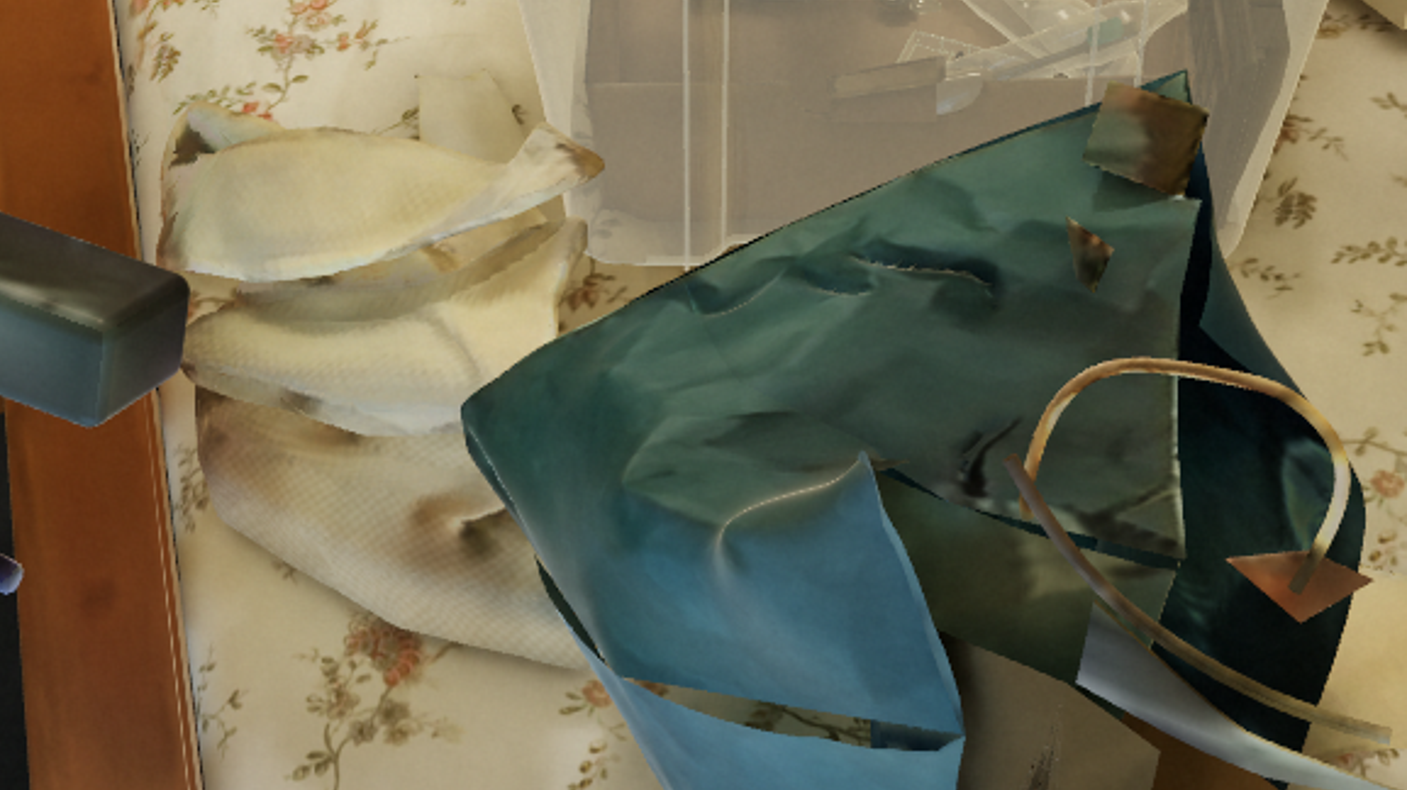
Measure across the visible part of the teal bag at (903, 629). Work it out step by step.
Actual size ≈ 29.7 cm
Endpoints: (639, 746), (1338, 437)
Size in the image = √((1338 − 639)² + (746 − 437)²) = 764 px
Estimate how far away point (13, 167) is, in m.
1.258
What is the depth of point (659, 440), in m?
0.944
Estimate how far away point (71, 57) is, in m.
1.305
